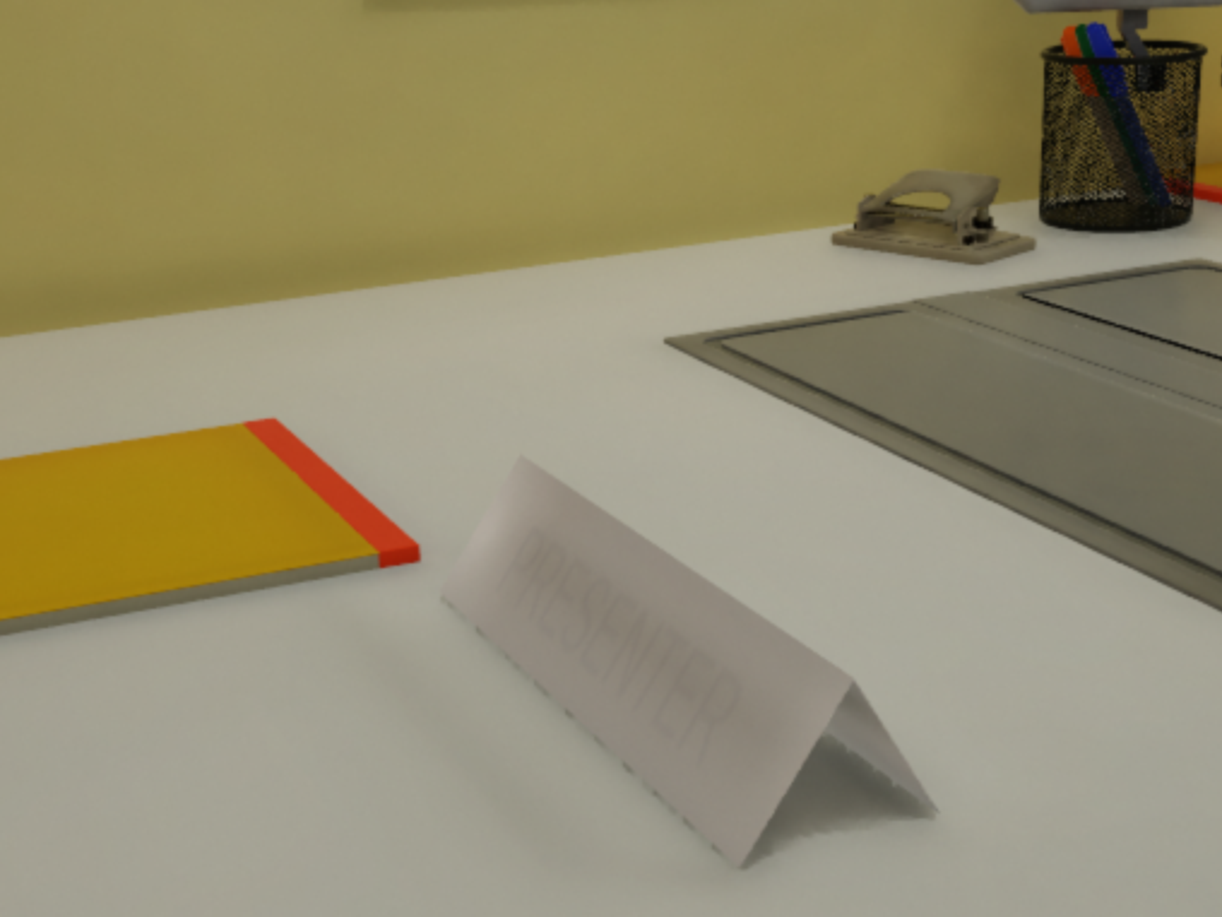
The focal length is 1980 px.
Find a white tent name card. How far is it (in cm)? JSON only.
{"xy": [530, 569], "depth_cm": 60.1}
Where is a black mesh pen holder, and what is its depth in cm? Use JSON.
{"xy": [1165, 217], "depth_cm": 113.5}
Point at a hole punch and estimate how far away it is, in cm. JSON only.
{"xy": [970, 244], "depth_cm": 106.7}
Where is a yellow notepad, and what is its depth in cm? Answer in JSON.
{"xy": [119, 523], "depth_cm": 71.0}
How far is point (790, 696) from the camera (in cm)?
47.5
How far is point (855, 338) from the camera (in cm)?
91.5
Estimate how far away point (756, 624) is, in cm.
49.9
